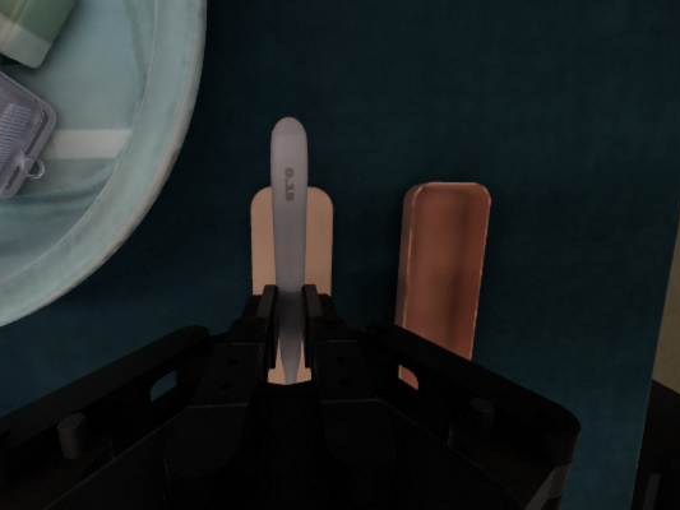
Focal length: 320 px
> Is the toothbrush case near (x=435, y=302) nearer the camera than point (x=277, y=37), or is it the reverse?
Point (x=277, y=37).
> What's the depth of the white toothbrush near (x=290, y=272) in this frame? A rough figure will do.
6 inches.
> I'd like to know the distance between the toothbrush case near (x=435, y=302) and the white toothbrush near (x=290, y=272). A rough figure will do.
5 inches.
